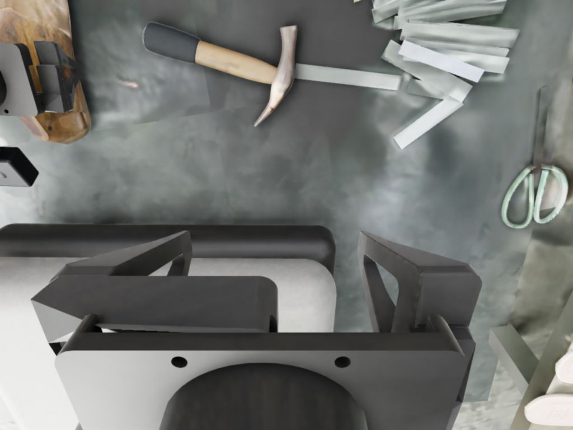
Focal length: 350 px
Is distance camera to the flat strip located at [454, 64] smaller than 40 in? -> Yes.
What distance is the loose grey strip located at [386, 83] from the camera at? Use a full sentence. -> The loose grey strip located at [386, 83] sits about 18.3 in away.
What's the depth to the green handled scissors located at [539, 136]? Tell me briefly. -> Depth: 19.3 in.
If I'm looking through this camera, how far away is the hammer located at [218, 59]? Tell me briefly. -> 17.0 in from the camera.
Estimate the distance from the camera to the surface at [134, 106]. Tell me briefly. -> About 18.9 in from the camera.
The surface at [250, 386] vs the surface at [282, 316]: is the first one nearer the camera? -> Yes.
